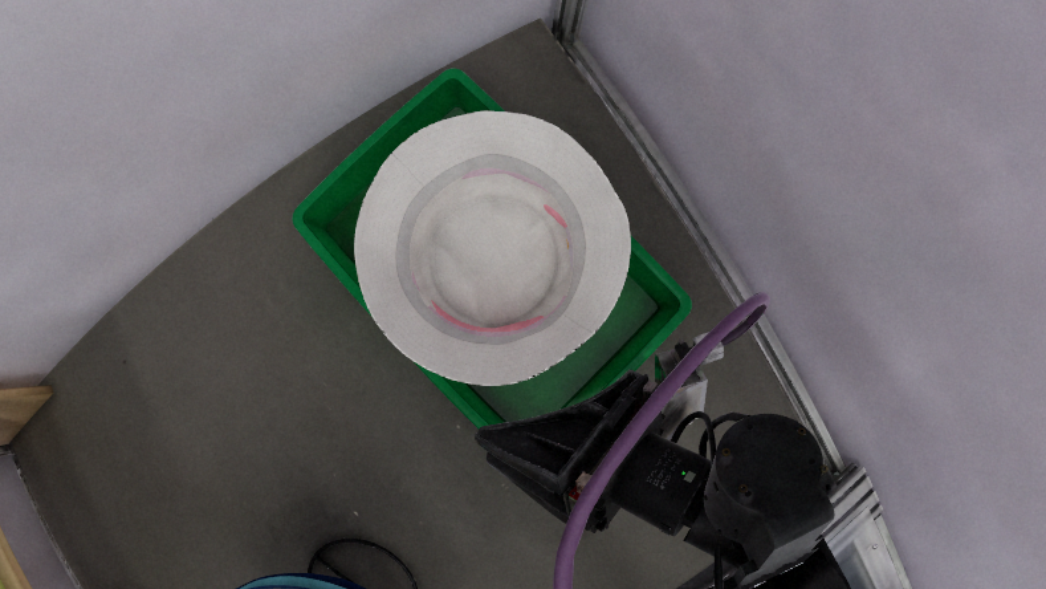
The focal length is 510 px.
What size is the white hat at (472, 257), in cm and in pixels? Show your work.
True span ≈ 23.7 cm
Edges: (380, 327), (597, 164)
Span in pixels = √((597 − 380)² + (327 − 164)²) = 271 px
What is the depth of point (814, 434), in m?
0.63
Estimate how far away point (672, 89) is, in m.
0.54
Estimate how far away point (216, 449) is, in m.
0.51
